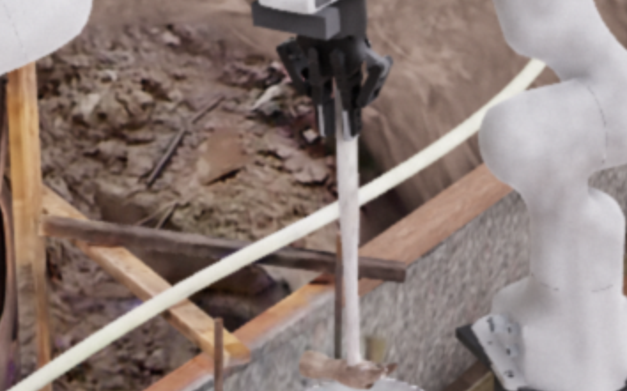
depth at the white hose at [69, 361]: 4.2 m.
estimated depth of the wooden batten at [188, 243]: 4.4 m.
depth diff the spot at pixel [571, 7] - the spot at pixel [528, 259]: -1.1 m.
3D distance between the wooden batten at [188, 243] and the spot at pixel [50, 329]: 0.3 m.
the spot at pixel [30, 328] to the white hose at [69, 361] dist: 0.3 m.
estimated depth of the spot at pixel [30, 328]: 4.4 m.
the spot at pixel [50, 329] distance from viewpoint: 4.6 m.
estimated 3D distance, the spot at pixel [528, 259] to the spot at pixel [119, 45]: 0.7 m.
